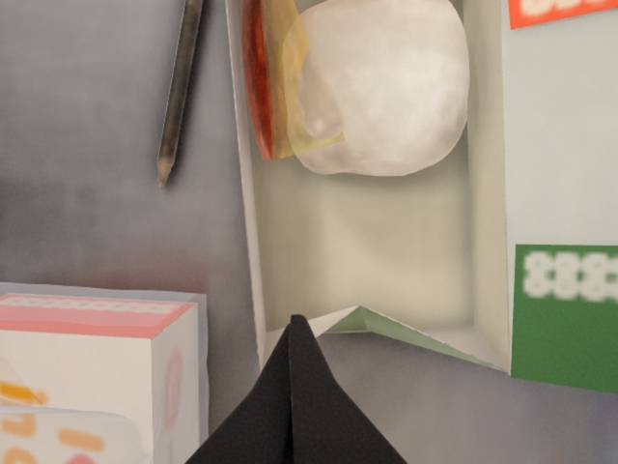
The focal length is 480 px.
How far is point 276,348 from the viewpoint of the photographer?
0.331 ft

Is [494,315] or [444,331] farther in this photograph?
[444,331]

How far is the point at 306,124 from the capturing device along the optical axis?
188mm

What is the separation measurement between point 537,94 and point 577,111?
0.045 feet

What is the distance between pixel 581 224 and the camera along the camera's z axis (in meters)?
0.159

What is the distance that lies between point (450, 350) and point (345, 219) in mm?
77

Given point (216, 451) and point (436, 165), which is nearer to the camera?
point (216, 451)

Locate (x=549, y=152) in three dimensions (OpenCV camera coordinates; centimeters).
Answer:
(8.0, -2.7, 16.1)

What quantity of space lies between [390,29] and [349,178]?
0.074 metres

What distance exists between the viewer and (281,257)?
23.7cm

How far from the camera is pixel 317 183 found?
231 millimetres

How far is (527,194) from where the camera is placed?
16.6 centimetres

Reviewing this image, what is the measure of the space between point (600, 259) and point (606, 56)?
0.209 ft

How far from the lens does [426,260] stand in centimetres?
23.0

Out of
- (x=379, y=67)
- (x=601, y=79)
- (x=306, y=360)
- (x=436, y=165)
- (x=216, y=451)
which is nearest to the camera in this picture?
(x=216, y=451)

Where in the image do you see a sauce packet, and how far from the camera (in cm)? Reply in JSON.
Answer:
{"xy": [269, 59], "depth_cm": 19.3}

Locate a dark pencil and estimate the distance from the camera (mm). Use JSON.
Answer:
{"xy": [179, 79], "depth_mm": 225}

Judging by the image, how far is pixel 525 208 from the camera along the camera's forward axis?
167mm

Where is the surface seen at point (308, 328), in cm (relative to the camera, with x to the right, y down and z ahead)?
(0.0, 2.1, 10.5)
